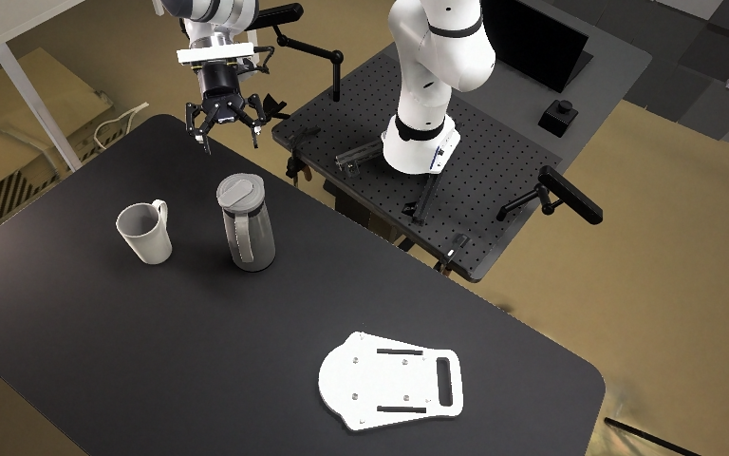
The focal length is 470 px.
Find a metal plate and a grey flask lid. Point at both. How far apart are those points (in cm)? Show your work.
Metal plate: pixel (363, 385), depth ≈ 91.1 cm
Grey flask lid: pixel (231, 196), depth ≈ 86.4 cm
Offset across the image ≈ 43.6 cm
Depth offset = 91.1 - 86.4 = 4.7 cm
Straight-line distance = √(offset across the image² + depth offset²) = √(43.6² + 4.7²) = 43.9 cm
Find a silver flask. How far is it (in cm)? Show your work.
Position in the image: (250, 256)
Opposite edges: (228, 242), (272, 233)
Apparent size = √((272 - 228)² + (242 - 233)²) = 45 px
Actual size ≈ 9.0 cm
Depth = focal length · actual size / apparent size = 470 · 9.0 / 45 = 94.0 cm
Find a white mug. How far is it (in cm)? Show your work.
Position in the image: (145, 220)
Opposite edges: (140, 203), (147, 263)
Apparent size = √((147 - 140)² + (263 - 203)²) = 60 px
Actual size ≈ 13.5 cm
Depth = focal length · actual size / apparent size = 470 · 13.5 / 60 = 105.8 cm
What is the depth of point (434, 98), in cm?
100.9
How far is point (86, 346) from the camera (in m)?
0.928
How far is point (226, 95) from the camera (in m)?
0.921
